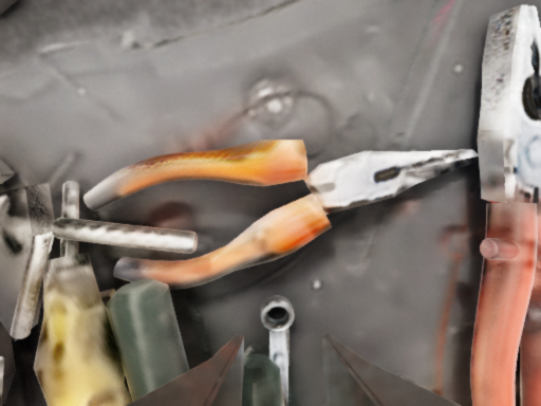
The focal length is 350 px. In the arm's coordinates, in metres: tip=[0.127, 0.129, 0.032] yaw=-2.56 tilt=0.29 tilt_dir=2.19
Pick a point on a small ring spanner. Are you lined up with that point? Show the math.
Small ring spanner: pixel (277, 347)
Where the gripper would land: (279, 302)
Offset right in the image ≈ -0.002 m
Offset up in the image ≈ -0.019 m
Image right, in the arm's axes = (cos(yaw), sin(yaw)) = (cos(-2.56), sin(-2.56)) = (-0.836, -0.549)
Image up, in the arm's axes = (-sin(yaw), cos(yaw)) = (0.549, -0.836)
Move = offset right × image right + offset up × image up = -0.002 × (-0.836, -0.549) + (-0.019) × (0.549, -0.836) = (-0.009, 0.017) m
New position = tip + move = (0.127, 0.129) + (-0.009, 0.017) = (0.118, 0.146) m
Length of the move = √((-0.009)² + 0.017²) = 0.019 m
Lined up (within 0.02 m)? 0.019 < 0.02, so yes
